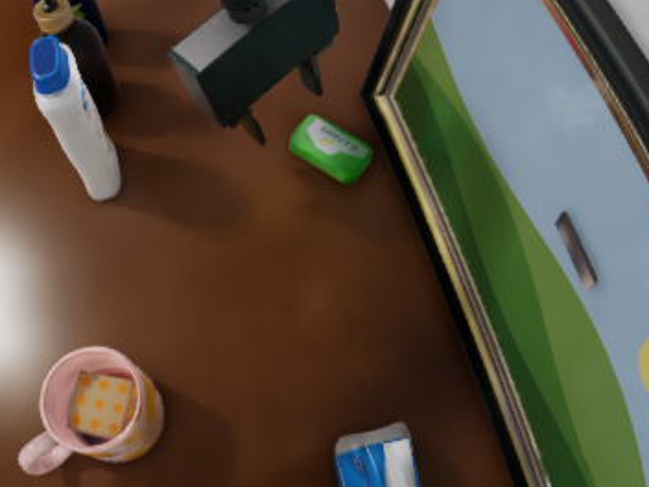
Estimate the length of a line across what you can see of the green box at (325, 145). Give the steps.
True size ≈ 9.0 cm
Endpoints: (296, 128), (364, 169)
Apparent size = sqrt((364 - 296)^2 + (169 - 128)^2) = 79 px
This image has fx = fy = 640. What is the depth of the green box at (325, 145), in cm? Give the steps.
Depth = focal length * true size / apparent size = 640 * 9.0 / 79 = 72.9 cm
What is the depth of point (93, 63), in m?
0.634
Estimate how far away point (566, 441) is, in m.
0.524
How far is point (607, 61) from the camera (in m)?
0.359
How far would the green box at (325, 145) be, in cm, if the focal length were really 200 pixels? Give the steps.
Depth = focal length * true size / apparent size = 200 * 9.0 / 79 = 22.8 cm
